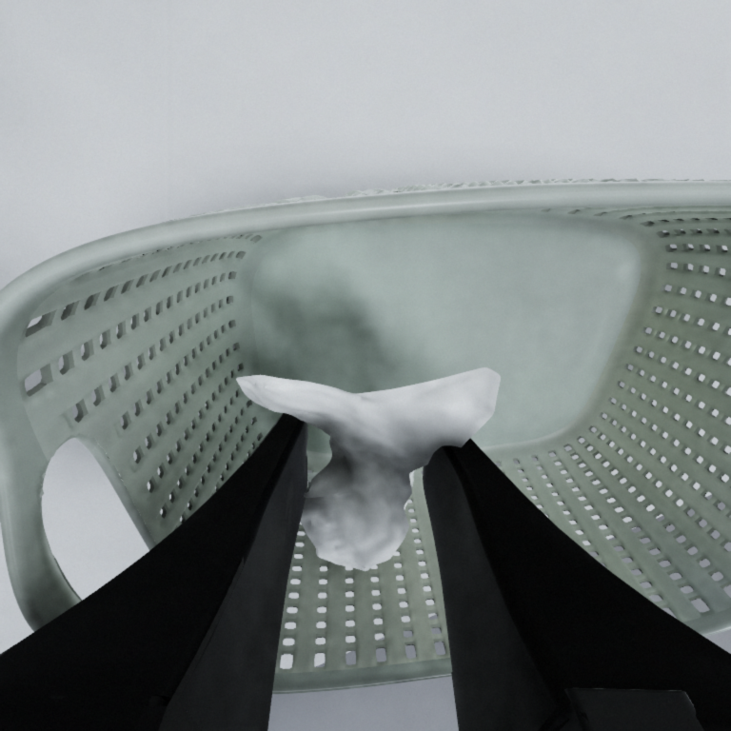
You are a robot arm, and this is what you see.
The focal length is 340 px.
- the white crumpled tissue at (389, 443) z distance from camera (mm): 78
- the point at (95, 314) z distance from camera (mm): 61
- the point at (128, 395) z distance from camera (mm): 78
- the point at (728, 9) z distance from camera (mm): 106
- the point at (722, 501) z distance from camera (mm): 133
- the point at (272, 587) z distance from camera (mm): 66
